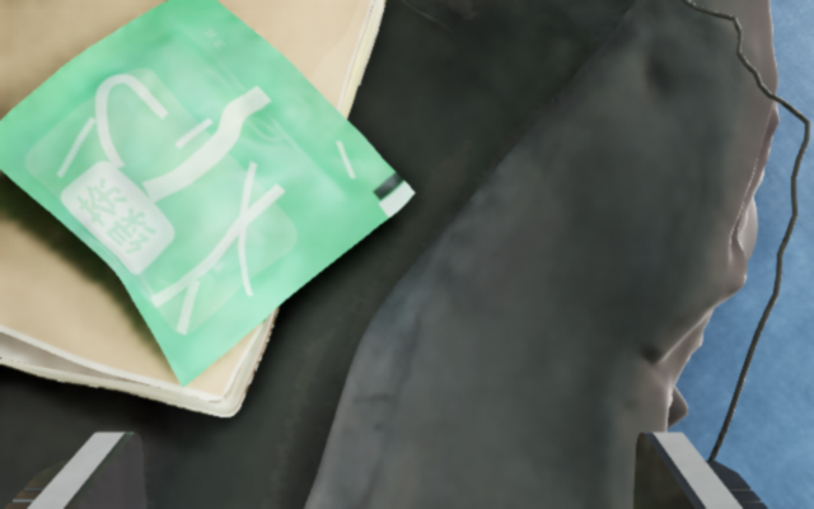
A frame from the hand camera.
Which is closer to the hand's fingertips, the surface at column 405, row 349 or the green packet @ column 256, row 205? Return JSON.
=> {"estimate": "surface at column 405, row 349"}
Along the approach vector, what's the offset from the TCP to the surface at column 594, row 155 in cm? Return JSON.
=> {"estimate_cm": 8.6}
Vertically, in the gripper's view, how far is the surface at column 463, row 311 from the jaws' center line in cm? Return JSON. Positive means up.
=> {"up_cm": 0.9}
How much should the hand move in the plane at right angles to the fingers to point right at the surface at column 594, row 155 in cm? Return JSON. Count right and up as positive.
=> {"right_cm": 5.2, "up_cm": 5.0}
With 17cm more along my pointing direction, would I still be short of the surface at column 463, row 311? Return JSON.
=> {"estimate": false}
